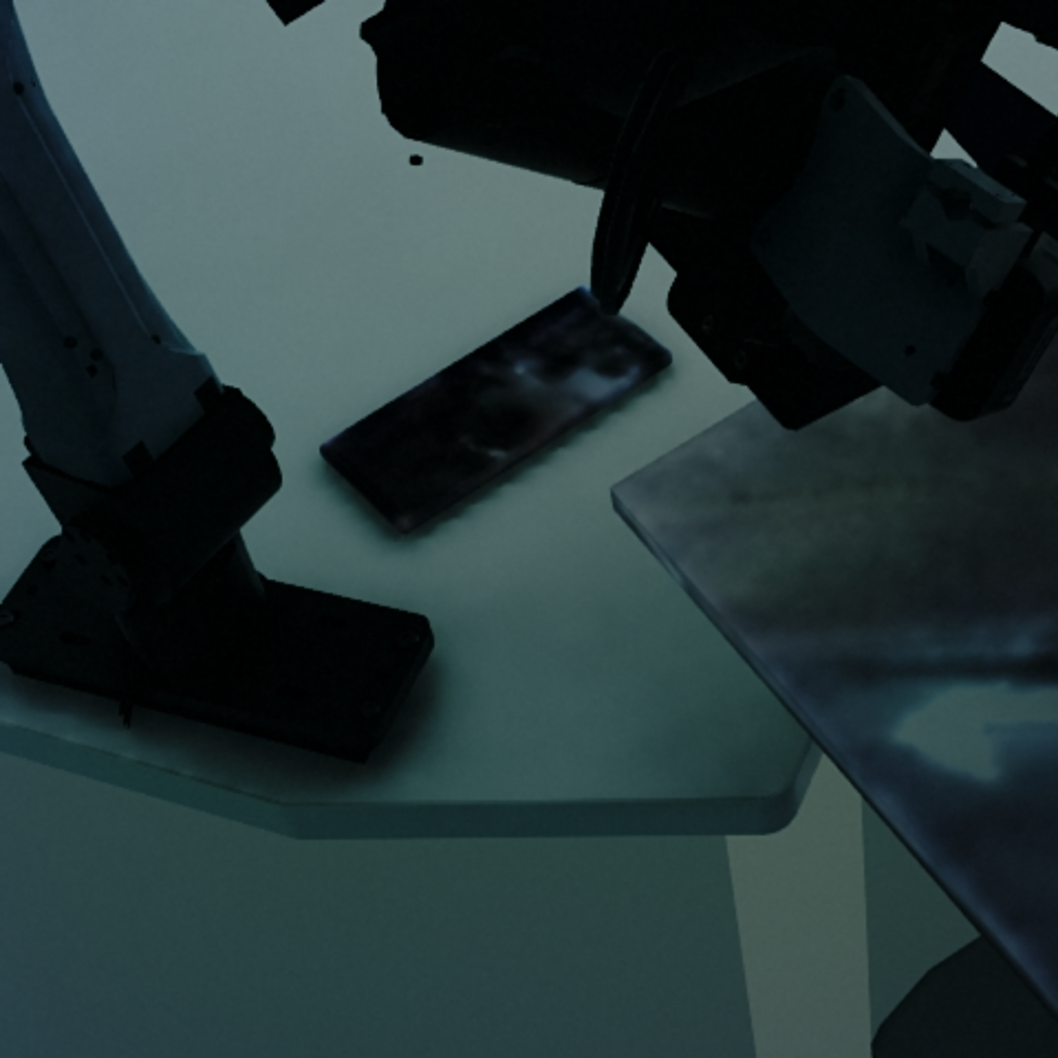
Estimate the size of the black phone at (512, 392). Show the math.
Physical span ≈ 16.8 cm
Endpoints: (359, 492), (629, 318)
Span in pixels = √((629 - 359)² + (492 - 318)²) = 321 px
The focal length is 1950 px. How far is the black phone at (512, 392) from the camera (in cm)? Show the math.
Distance = focal length · physical span / span in pixels = 1950 · 16.8 / 321 = 102.1 cm
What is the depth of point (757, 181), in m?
0.497
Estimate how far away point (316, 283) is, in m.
1.056
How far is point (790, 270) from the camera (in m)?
0.496
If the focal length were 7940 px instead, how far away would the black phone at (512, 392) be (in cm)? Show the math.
Distance = focal length · physical span / span in pixels = 7940 · 16.8 / 321 = 415.6 cm
